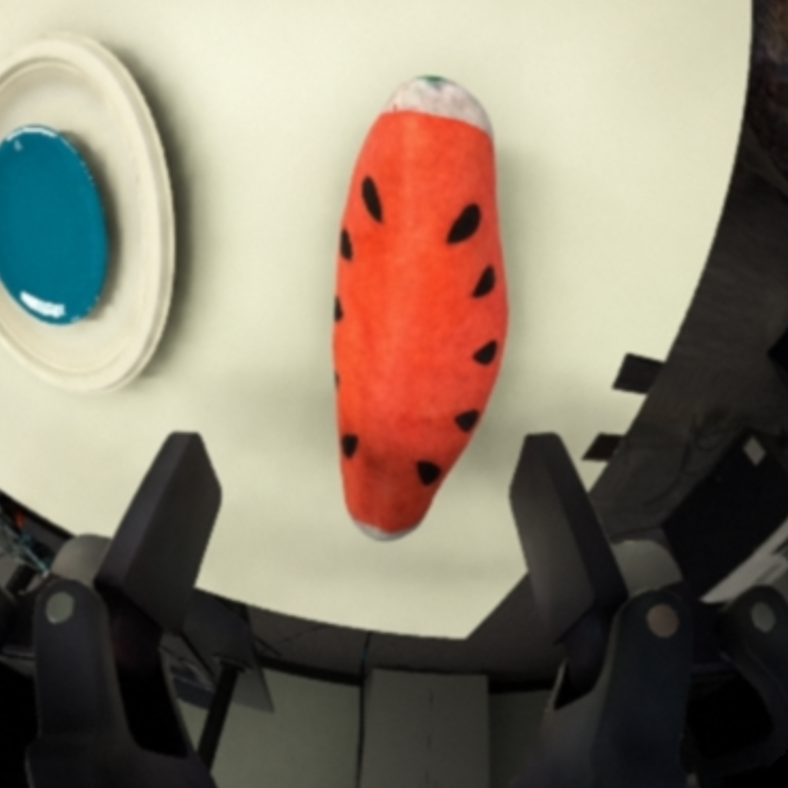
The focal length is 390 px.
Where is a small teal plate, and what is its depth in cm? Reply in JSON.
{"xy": [50, 177], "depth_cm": 11.7}
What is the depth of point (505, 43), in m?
0.095
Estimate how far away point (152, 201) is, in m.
0.112
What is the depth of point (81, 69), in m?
0.087
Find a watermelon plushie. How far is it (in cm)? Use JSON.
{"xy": [441, 346], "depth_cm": 10.3}
